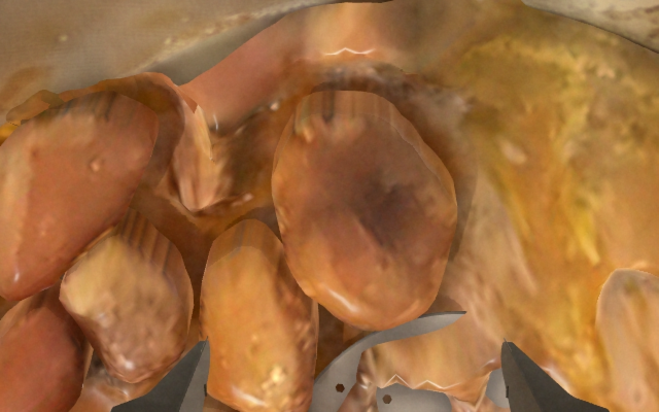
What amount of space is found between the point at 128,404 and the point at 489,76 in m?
0.16

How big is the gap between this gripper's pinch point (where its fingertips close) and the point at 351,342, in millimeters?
57

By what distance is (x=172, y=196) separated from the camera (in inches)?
9.17

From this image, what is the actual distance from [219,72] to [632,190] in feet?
0.42

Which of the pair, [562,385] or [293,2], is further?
[293,2]

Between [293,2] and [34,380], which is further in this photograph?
[293,2]

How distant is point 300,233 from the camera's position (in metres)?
0.21

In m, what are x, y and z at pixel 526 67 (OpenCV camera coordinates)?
(0.063, -0.044, 0.244)

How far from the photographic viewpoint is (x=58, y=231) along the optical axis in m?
0.21

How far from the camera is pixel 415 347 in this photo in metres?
0.22

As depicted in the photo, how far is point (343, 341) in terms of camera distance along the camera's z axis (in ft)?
0.77

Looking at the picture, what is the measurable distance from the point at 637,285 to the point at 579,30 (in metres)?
0.08

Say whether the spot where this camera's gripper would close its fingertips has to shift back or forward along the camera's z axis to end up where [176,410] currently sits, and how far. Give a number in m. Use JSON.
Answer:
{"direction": "back", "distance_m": 0.038}

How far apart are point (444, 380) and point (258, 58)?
0.359 feet

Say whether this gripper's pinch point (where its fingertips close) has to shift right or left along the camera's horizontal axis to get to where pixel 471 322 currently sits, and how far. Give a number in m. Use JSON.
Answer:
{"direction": "right", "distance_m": 0.036}

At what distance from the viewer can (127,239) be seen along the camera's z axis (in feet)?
0.72

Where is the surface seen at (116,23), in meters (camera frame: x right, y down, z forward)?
(-0.060, -0.052, 0.216)

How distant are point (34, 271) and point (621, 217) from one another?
0.565 ft

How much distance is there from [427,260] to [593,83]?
0.272ft

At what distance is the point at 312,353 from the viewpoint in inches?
8.53

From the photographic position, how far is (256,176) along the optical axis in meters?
0.24

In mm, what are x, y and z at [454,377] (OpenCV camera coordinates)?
(35, 48, 215)

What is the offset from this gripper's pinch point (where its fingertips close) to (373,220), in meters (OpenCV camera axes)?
(0.007, -0.027, 0.043)

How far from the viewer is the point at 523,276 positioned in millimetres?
219
